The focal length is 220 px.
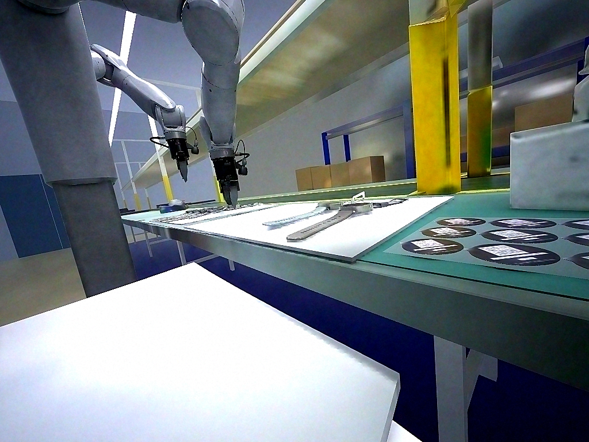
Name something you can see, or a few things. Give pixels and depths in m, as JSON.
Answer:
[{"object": "black round sticker", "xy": [532, 256], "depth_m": 0.114}, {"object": "watch", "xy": [307, 233], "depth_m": 0.223}]

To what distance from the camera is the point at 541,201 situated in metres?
0.212

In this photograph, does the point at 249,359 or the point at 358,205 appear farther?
the point at 358,205

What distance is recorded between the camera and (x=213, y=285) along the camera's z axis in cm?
29.3

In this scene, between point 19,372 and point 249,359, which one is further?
point 19,372

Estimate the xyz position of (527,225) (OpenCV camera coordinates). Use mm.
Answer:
(172, 3, 164)

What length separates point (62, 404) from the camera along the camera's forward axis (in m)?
0.139

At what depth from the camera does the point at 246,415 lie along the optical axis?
0.116 metres

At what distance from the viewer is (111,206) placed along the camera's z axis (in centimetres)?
52.7

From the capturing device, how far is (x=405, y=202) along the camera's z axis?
0.367 meters

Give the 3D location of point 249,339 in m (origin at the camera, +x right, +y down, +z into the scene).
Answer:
(-0.035, 0.093, 0.175)

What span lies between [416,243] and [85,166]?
64.6 centimetres

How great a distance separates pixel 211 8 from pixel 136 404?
0.519 m

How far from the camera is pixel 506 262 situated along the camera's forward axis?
112 mm

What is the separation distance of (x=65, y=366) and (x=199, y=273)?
0.589ft

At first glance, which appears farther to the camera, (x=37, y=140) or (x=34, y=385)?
(x=37, y=140)

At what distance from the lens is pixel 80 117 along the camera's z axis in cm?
47.2

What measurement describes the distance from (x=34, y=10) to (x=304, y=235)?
659 millimetres
